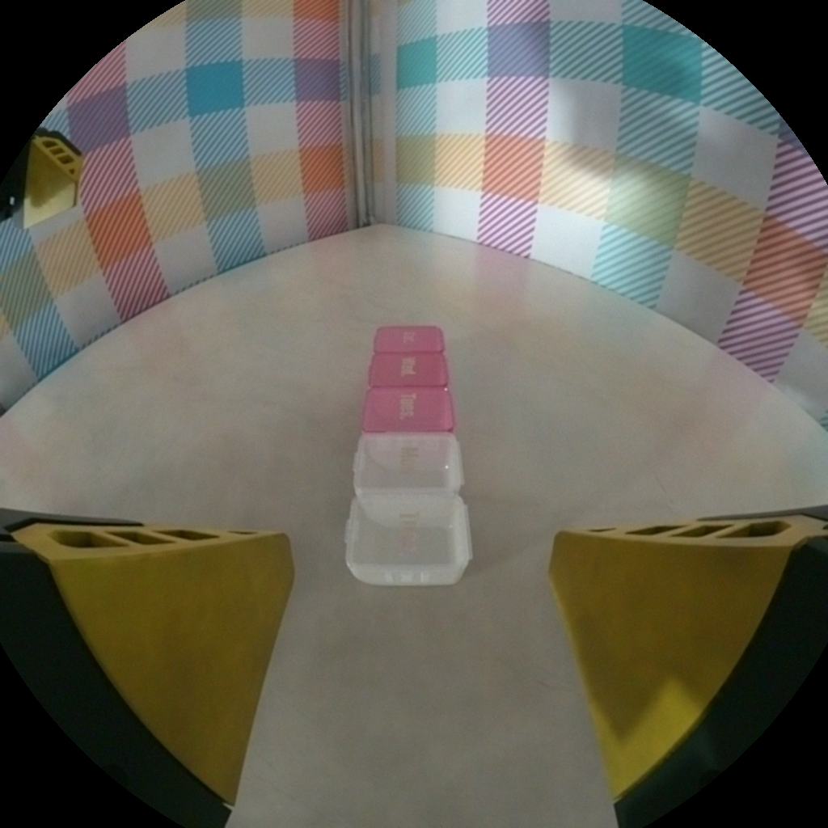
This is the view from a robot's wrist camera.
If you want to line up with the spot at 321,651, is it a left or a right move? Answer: left
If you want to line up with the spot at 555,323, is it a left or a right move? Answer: right
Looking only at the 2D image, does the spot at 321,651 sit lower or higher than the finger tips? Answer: lower
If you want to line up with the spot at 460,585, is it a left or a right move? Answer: right
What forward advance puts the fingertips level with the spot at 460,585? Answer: around 3.3 cm
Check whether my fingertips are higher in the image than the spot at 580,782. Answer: yes
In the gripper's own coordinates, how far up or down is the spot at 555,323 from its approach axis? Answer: 9.2 cm up
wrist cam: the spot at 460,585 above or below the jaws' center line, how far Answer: 3.2 cm down
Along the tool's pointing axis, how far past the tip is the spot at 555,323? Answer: around 18.6 cm
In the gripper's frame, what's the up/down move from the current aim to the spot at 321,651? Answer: 4.9 cm down
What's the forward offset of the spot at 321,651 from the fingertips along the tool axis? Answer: around 1.2 cm
